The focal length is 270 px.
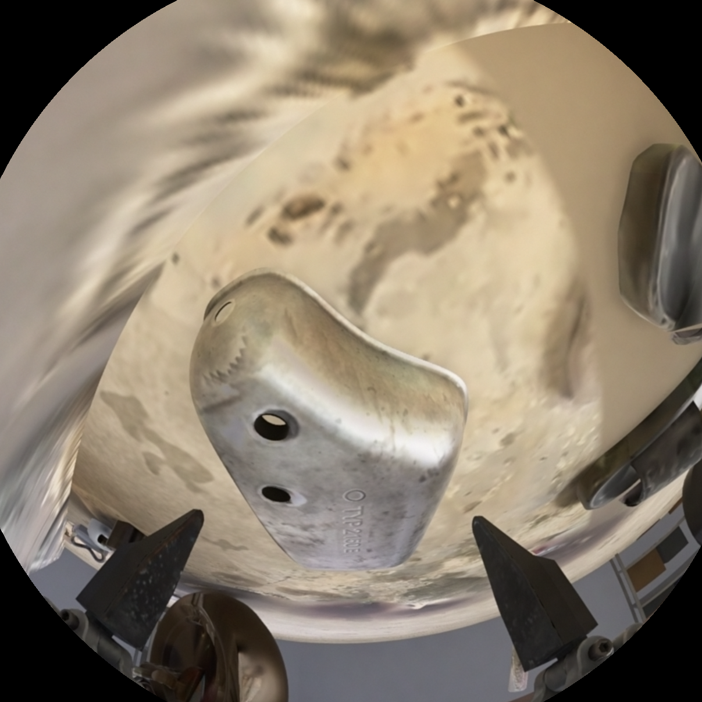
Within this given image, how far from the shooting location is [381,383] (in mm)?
89

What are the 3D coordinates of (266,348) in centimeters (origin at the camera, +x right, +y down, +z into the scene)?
(-2.2, -0.1, 6.8)

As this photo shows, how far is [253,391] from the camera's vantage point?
6.8 centimetres

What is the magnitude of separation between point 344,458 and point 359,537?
0.201 feet

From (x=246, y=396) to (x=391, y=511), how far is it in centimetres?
7.5

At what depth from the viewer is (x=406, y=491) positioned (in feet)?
0.296

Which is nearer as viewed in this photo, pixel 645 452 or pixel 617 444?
pixel 645 452

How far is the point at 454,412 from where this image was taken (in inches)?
3.73

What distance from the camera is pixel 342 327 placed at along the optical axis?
9.7 cm

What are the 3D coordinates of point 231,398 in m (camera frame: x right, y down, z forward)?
(-0.032, 0.013, 0.069)

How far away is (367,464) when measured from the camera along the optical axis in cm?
8.2

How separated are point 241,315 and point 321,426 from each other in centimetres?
3.8

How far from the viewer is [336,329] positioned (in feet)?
0.305

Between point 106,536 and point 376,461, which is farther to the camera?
point 106,536

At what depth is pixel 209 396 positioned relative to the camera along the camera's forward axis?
0.227ft

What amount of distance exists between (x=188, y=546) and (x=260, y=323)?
0.082 metres

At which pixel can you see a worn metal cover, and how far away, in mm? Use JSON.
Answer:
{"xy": [338, 478], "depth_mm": 84}

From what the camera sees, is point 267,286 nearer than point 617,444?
Yes
